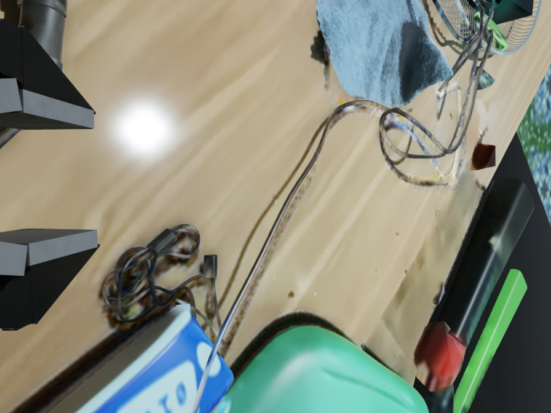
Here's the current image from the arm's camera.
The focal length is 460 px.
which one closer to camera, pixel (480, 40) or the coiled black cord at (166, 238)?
The coiled black cord at (166, 238)
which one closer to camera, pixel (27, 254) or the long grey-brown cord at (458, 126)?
Pixel (27, 254)
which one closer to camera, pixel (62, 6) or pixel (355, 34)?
Pixel (62, 6)
